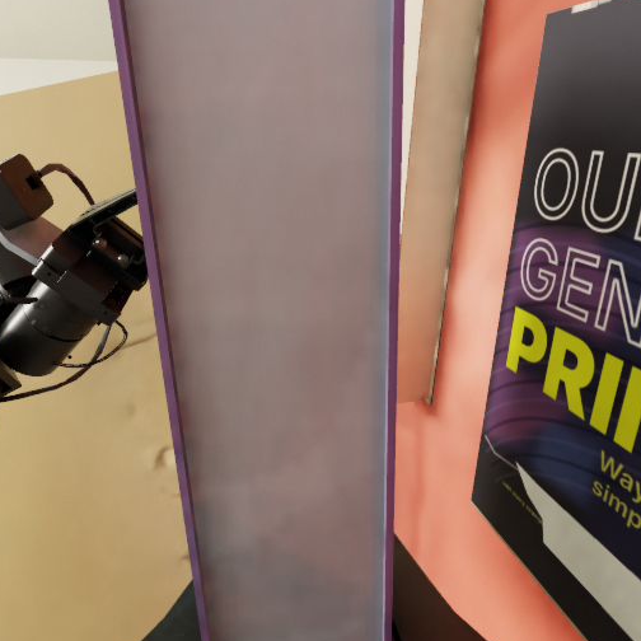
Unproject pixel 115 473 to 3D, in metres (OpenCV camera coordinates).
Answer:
(-0.248, 0.184, 0.616)

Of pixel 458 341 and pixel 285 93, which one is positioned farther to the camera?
pixel 458 341

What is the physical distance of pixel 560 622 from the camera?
0.237 meters

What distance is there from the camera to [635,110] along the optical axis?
14.6 cm

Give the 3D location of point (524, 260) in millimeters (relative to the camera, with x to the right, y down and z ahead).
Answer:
(78, -23, 197)

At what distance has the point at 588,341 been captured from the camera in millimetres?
173

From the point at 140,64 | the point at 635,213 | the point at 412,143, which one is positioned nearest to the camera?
the point at 140,64

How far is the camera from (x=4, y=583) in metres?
0.561

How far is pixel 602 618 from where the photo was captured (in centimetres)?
18.3

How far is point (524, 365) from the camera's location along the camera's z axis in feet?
0.672

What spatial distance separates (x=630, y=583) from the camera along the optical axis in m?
0.169

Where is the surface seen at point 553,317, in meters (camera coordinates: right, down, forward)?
(0.083, -0.001, 0.186)

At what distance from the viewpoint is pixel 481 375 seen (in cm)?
27.2

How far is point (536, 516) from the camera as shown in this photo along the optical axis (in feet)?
0.686

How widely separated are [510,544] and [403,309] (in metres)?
0.126

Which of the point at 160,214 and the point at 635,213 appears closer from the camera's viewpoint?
the point at 160,214

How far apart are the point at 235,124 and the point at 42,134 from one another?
2.546ft

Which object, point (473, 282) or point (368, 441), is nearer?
point (368, 441)

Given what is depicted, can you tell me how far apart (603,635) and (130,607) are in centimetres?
55.5

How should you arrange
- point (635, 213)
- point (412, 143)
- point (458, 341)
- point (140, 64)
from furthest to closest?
point (458, 341)
point (412, 143)
point (635, 213)
point (140, 64)

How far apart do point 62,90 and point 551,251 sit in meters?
0.735

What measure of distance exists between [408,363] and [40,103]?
65.9 centimetres
